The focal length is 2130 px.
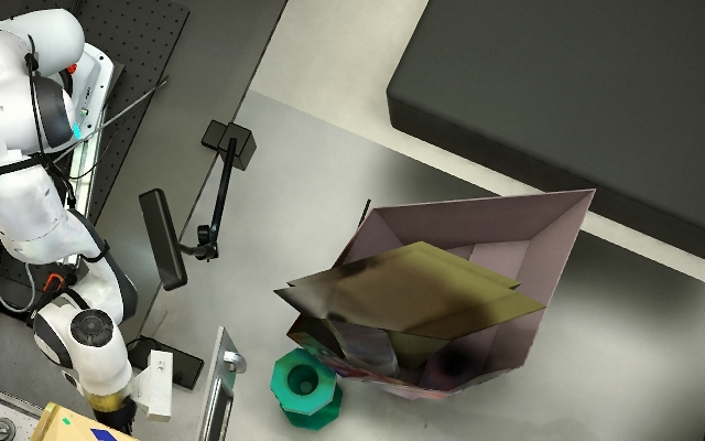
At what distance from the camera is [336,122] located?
15.328 ft

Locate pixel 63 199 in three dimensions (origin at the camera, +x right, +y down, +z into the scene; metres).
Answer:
(-0.531, -0.039, 3.908)

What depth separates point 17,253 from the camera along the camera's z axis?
331.0 centimetres

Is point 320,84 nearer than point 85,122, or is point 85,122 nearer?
point 85,122

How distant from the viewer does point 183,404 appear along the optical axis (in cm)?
452.4

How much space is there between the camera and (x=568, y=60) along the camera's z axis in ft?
14.523

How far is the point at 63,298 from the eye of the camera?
3.485m

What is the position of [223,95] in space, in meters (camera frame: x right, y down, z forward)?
(-0.241, -0.232, 3.955)

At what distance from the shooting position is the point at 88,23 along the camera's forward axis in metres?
3.997

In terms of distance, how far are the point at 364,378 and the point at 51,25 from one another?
43.39 inches

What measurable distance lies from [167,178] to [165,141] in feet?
0.232

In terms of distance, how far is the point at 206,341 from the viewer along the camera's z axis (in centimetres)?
455.8

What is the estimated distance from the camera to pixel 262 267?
4.594 metres

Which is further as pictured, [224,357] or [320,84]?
[320,84]

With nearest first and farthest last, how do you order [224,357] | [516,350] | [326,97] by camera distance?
[224,357] < [516,350] < [326,97]

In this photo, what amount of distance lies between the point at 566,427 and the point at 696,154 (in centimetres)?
63.1

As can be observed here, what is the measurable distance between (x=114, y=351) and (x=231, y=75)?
0.751m
